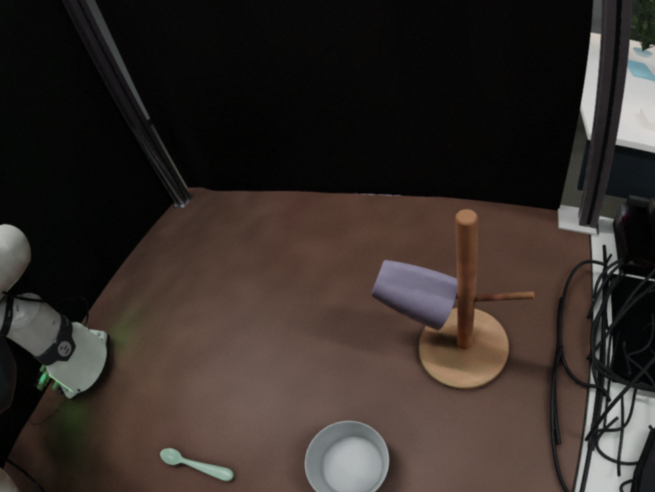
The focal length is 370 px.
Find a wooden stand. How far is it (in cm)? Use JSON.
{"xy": [476, 346], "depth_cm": 56.6}
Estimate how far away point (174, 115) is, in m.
0.881
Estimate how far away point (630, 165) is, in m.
0.853
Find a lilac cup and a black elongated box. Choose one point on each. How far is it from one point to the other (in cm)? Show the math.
Lilac cup: at (390, 288), depth ≈ 48.4 cm
Black elongated box: at (649, 485), depth ≈ 34.6 cm
Difference across the image ≈ 44.4 cm
Depth difference = 48.4 − 34.6 = 13.8 cm
Straight-line distance = √(difference across the image² + depth difference²) = √(44.4² + 13.8²) = 46.5 cm
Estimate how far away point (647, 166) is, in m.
0.824
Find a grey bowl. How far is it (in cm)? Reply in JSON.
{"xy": [329, 466], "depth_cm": 50.7}
